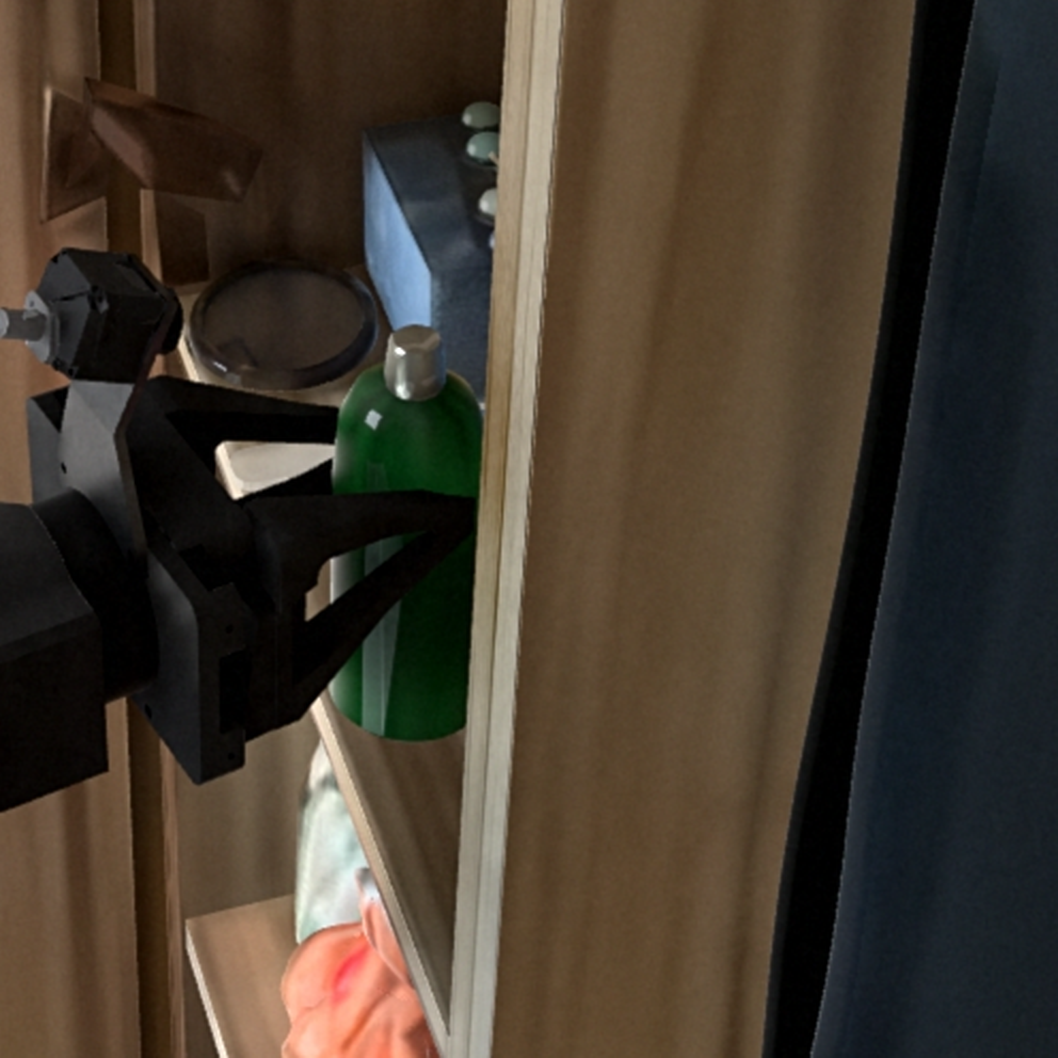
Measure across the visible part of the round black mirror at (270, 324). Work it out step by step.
Physical size ≈ 7.0 cm
Opposite edges: (190, 324), (377, 324)
Size in pixels = 377 − 190 = 187 px
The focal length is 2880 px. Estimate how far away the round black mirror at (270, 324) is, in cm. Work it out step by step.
Depth = focal length × physical size / size in pixels = 2880 × 7.0 / 187 = 107.8 cm
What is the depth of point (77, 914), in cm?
132.2
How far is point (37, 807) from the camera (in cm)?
127.1
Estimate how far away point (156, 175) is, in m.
1.057
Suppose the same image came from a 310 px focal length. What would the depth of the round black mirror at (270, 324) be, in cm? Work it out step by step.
Depth = focal length × physical size / size in pixels = 310 × 7.0 / 187 = 11.6 cm
